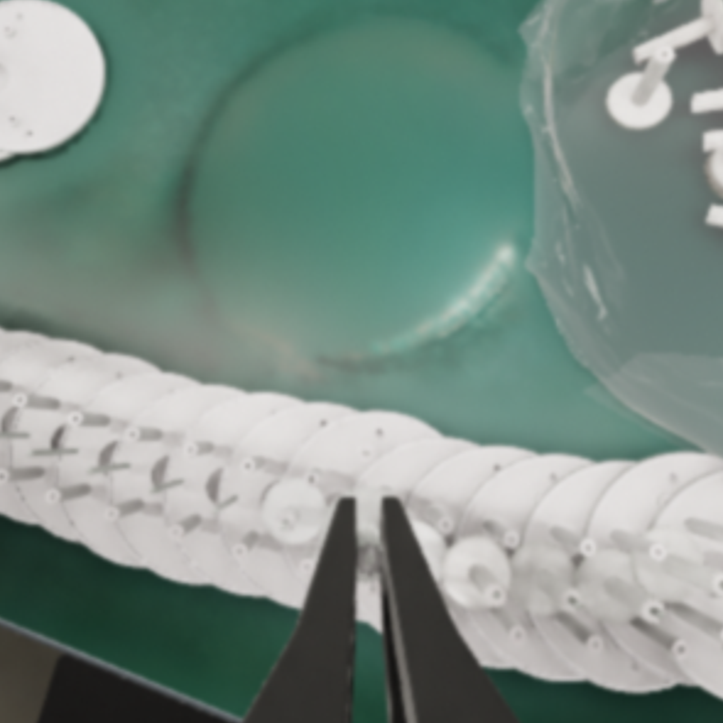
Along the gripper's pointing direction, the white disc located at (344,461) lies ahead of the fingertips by 2.2 inches.
